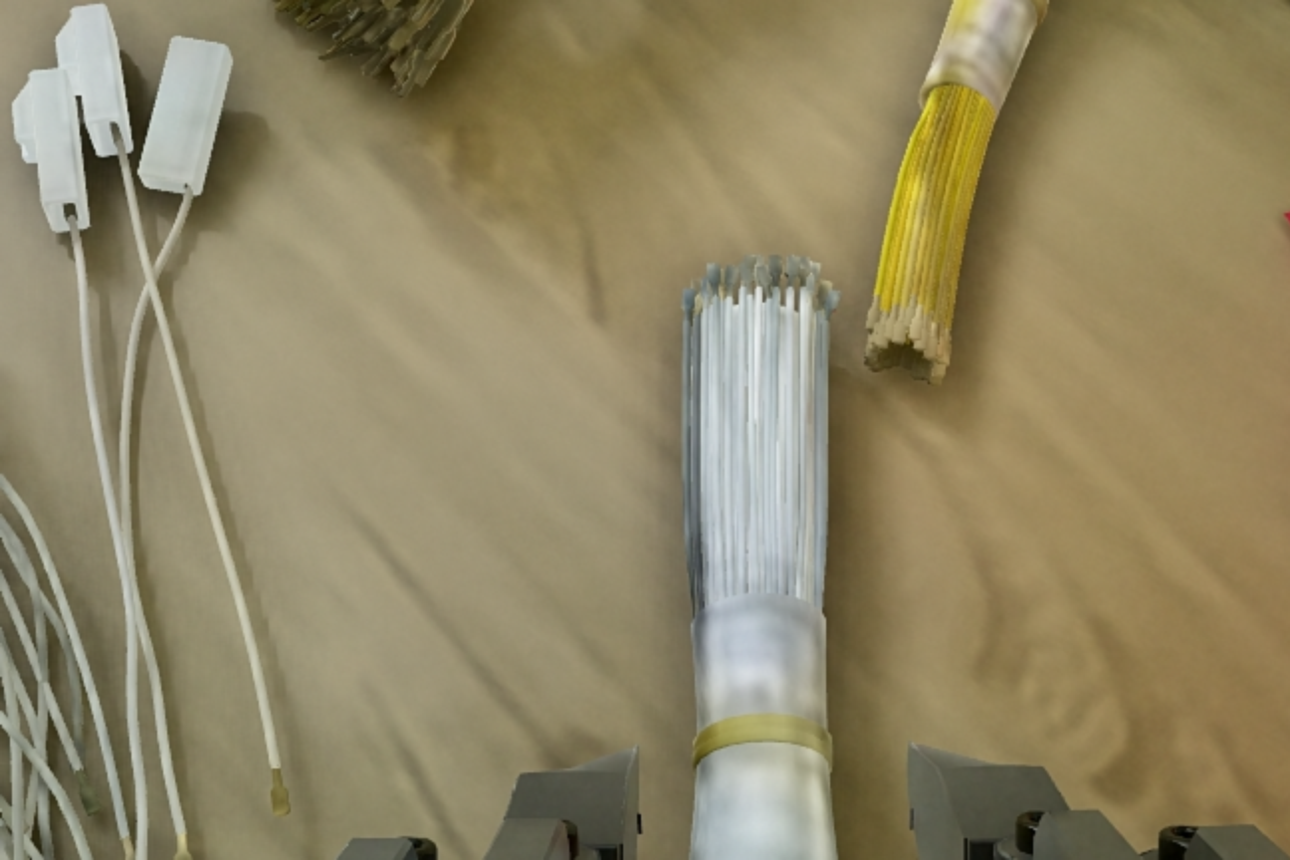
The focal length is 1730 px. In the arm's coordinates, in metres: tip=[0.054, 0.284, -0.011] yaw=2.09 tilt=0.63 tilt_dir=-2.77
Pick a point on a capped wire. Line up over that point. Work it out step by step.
Capped wire: pixel (52, 130)
Spot straight below the gripper: (757, 787)
Offset right in the picture ≈ -0.112 m
Offset up in the picture ≈ 0.107 m
Picture right, in the arm's axes = (cos(yaw), sin(yaw)) = (cos(2.09), sin(2.09)) = (-0.496, 0.868)
Picture up, in the arm's axes = (-sin(yaw), cos(yaw)) = (-0.868, -0.496)
Move = offset right × picture right + offset up × picture up = -0.112 × (-0.496, 0.868) + 0.107 × (-0.868, -0.496) = (-0.037, -0.150) m
Goal = tip + move = (0.054, 0.284) + (-0.037, -0.150) = (0.017, 0.134) m
Distance to move = √((-0.037)² + (-0.150)²) = 0.154 m
Lined up before moving (within 0.02 m)? 0.154 ≥ 0.02, so no
